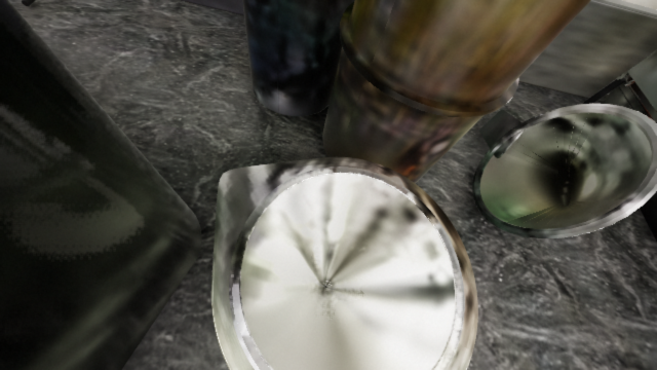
Prompt: Looking at this photo, would you say the spot at pixel (x=179, y=181) is nearer to the camera than the spot at pixel (x=512, y=48)? Reply YES or NO.
Response: NO

Prompt: Looking at this photo, would you say the spot at pixel (x=523, y=332) is nearer to the camera than the spot at pixel (x=318, y=338)? Reply YES or NO.
Response: NO

Prompt: Looking at this photo, would you say the spot at pixel (x=506, y=332) is nearer to the camera than the spot at pixel (x=381, y=194)? Reply YES or NO.
Response: NO

Prompt: Please report the distance between the lens and the spot at pixel (x=296, y=274).
Response: 145 millimeters

Prompt: So how far is the spot at pixel (x=179, y=181) from the spot at pixel (x=318, y=338)?
Response: 158 millimeters

